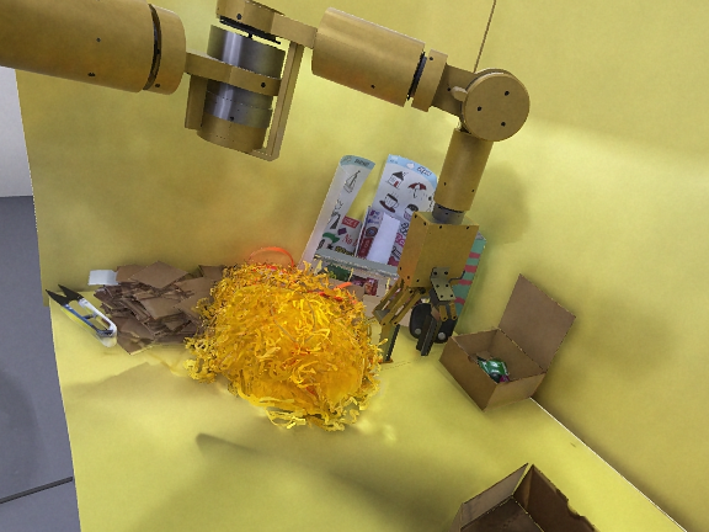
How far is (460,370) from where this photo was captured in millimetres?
636

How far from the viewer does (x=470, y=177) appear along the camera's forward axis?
19.91 inches

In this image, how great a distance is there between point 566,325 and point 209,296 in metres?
0.51

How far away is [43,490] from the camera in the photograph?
3.651ft

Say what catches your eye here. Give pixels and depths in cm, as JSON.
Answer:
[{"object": "white curled sticker sheet", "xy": [348, 184], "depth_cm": 76.0}, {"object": "open brown box", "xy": [534, 309], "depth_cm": 63.8}, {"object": "shredded paper mound", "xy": [276, 373], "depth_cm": 52.2}]

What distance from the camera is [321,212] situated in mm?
696

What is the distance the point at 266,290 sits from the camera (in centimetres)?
59.9

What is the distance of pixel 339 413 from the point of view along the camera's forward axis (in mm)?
535

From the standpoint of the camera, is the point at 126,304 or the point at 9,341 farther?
the point at 9,341

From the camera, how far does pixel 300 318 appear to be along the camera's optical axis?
22.41 inches

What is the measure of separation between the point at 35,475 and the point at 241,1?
50.65 inches

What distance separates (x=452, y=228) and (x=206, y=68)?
0.33 meters

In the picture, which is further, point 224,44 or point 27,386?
point 27,386

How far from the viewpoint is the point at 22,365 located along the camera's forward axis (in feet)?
4.72

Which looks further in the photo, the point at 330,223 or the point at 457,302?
the point at 330,223

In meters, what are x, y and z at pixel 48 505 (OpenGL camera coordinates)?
(-0.745, -0.586, -1.085)

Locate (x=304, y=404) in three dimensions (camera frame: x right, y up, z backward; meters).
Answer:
(-0.061, -0.172, -0.533)

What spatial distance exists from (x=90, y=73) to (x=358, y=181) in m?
0.46
